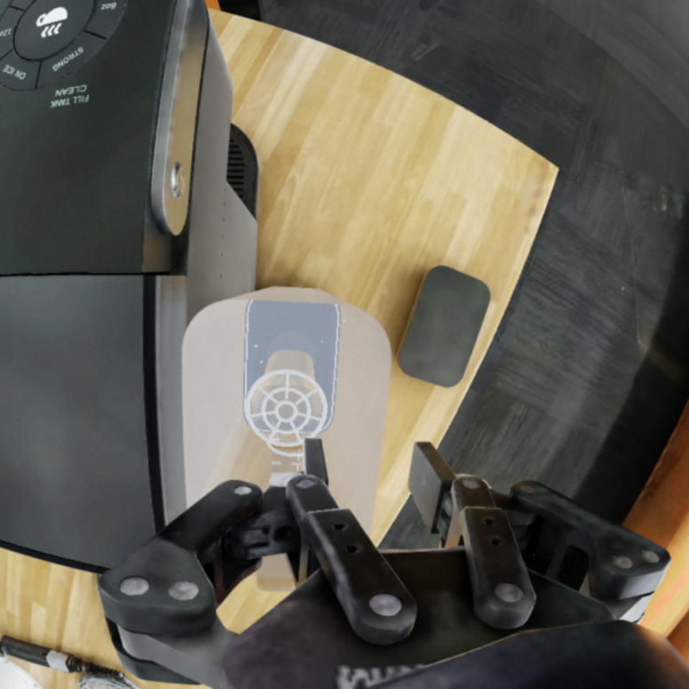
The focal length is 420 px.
| TCP lateral offset to the water reservoir lid at <444, 318> | 12.1 centimeters right |
| shift to point the gripper at pixel <418, 322> | 9.3 centimeters right, then 3.2 centimeters up |
| forward reach from the jaw tips to the water reservoir lid at <444, 318> | 25.3 centimeters |
